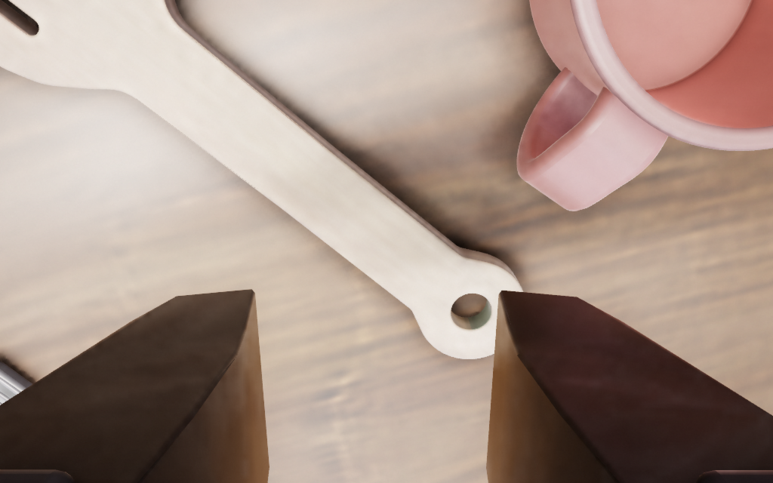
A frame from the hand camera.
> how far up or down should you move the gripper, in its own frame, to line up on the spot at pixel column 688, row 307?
23 mm down
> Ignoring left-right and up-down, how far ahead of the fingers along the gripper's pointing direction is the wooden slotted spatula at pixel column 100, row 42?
about 54 mm
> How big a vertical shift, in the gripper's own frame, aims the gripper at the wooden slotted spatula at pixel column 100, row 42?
39 mm up
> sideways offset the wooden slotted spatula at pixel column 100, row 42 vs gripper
55 mm left
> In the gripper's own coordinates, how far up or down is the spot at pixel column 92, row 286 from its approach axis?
15 mm down
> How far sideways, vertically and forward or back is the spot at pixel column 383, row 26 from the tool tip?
1 mm left, 43 mm up, 65 mm forward
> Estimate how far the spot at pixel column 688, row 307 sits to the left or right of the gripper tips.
75 mm right
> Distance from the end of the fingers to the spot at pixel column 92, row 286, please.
about 94 mm
